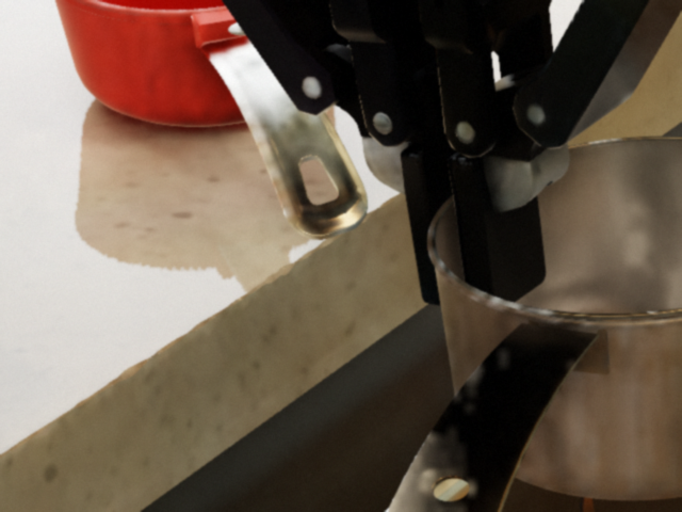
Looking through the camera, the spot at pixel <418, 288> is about 24 inches away.
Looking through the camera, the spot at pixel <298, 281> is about 22 inches away.
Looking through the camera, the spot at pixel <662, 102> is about 27 inches away.
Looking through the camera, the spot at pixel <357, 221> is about 22 inches away.
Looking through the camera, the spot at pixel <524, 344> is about 18 inches away.
